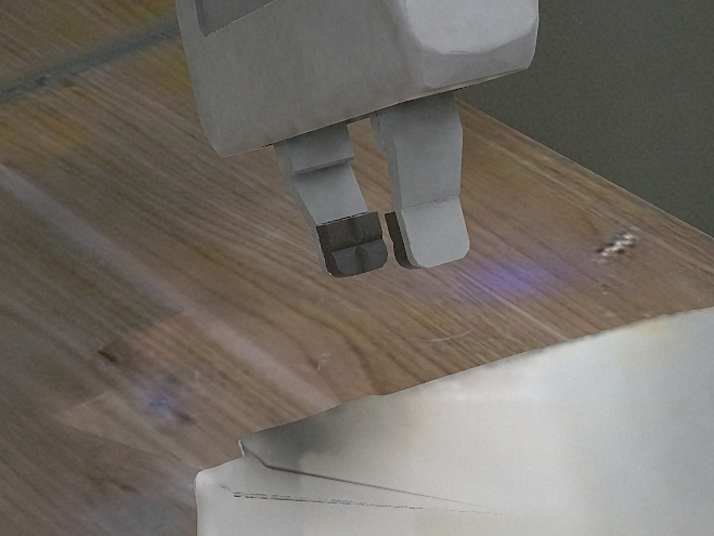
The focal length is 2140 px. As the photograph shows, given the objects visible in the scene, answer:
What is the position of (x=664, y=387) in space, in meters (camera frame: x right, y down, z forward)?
(0.090, 0.035, 0.628)

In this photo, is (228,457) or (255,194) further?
(255,194)

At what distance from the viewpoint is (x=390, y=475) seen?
0.599 m

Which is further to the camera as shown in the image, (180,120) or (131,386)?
(180,120)

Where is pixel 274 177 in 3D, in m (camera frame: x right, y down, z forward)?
(-0.040, -0.045, 1.049)

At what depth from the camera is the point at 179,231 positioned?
3.312 feet

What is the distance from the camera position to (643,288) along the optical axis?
3.149 ft

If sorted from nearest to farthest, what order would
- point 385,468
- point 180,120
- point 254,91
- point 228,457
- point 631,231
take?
1. point 385,468
2. point 254,91
3. point 228,457
4. point 631,231
5. point 180,120

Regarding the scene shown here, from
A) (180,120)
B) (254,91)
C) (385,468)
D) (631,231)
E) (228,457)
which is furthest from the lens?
(180,120)

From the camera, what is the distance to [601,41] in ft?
5.859

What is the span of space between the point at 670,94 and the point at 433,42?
1.361m

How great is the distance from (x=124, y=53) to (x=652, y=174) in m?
0.841

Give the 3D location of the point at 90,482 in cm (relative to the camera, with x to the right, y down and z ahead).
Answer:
(-10.6, 8.5, 85.4)

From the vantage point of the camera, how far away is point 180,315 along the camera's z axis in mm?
951

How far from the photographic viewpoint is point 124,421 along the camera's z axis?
887mm

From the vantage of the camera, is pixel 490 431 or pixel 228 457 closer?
pixel 490 431

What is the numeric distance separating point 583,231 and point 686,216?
0.984 metres

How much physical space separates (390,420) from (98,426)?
305 mm

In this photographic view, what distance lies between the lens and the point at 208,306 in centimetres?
95.6

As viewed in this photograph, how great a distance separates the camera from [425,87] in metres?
0.548

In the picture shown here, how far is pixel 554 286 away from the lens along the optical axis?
96.3cm

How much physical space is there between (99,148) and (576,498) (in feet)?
1.700

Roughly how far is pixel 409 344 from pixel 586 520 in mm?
323
